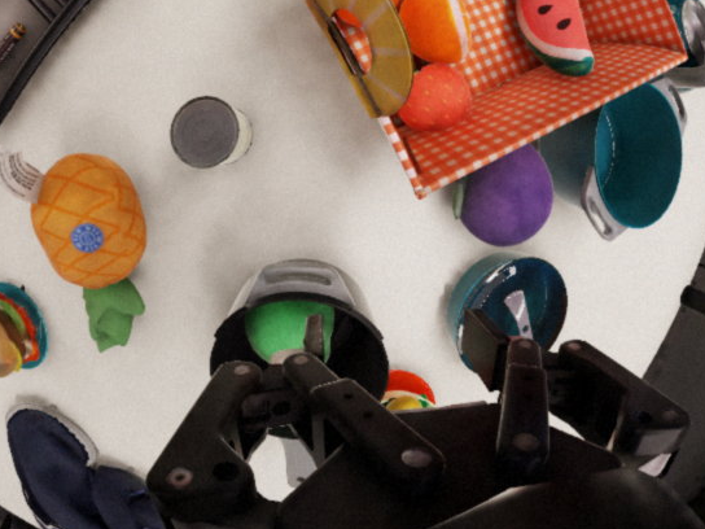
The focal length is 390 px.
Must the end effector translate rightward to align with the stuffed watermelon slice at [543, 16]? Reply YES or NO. YES
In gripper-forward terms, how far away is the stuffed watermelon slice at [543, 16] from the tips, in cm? Roughly 8.6 cm.
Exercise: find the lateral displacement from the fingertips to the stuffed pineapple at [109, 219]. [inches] Should be 6.5 in left.
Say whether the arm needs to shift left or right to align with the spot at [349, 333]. That's left.
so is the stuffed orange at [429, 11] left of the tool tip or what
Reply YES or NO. NO
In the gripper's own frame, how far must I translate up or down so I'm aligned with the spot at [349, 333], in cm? It's 6.6 cm down.
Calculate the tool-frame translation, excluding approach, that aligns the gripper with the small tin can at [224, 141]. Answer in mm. It's 90 mm left and 85 mm up.
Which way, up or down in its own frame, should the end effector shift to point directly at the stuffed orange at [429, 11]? Shift up.
